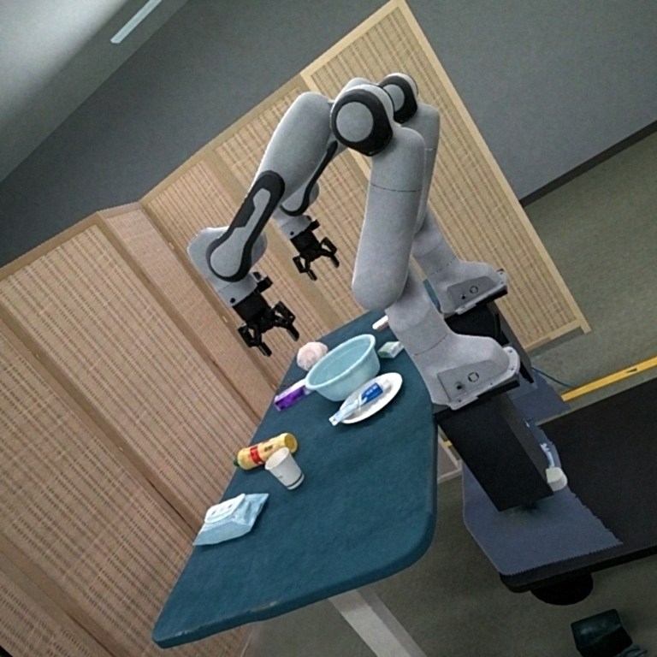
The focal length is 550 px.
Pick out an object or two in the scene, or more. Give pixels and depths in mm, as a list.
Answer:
- purple toothpaste carton [296,389]: 1884 mm
- white paper cup [281,465]: 1356 mm
- light blue basin [357,364]: 1571 mm
- light blue wipes pack [239,511]: 1356 mm

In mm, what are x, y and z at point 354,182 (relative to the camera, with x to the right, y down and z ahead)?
(118, -658, 2468)

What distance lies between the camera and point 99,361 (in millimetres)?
2078

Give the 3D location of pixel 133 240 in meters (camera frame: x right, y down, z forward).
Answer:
(-0.831, -0.373, 2.325)

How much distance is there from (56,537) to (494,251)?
2.072m

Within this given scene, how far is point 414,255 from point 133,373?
1202 millimetres

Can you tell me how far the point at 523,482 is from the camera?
4.230 feet

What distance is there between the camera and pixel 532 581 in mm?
1420

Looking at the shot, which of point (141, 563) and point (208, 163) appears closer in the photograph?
point (141, 563)

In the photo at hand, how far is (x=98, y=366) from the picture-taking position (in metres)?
2.073

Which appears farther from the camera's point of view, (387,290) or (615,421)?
(615,421)

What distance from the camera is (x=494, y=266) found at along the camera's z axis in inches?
99.79

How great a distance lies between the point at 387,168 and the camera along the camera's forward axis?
105.7cm

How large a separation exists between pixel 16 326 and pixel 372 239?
145.5cm

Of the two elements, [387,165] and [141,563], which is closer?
[387,165]

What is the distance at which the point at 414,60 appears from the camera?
2.245 meters

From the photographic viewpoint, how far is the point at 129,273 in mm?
2199

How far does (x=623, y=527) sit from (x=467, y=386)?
60.5 cm
